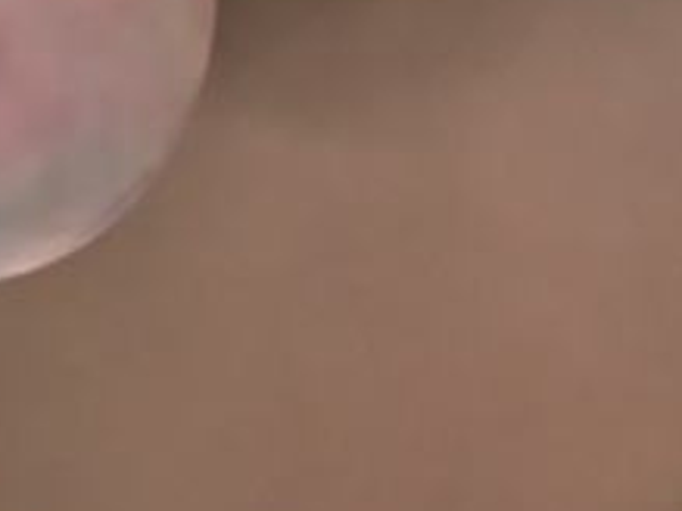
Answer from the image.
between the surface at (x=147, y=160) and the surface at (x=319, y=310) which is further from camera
It's the surface at (x=319, y=310).

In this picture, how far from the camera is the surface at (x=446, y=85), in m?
Estimated at 0.342 m.

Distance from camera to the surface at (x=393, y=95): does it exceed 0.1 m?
yes

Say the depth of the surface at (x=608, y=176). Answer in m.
Roughly 0.346 m.

